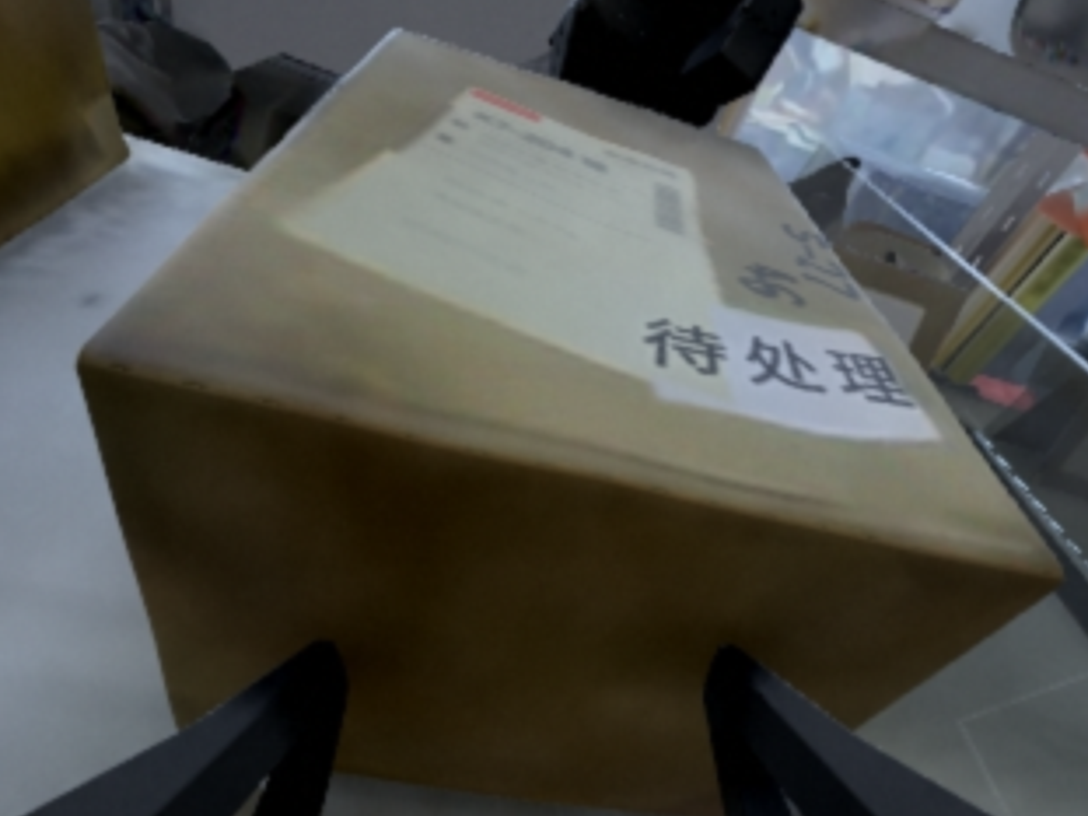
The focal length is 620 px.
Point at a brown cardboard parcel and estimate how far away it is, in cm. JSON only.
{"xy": [631, 415], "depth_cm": 9.0}
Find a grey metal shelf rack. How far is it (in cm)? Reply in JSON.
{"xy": [1079, 124], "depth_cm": 41.2}
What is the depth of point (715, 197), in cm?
18.5
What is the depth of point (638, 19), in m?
0.225
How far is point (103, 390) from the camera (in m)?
0.069
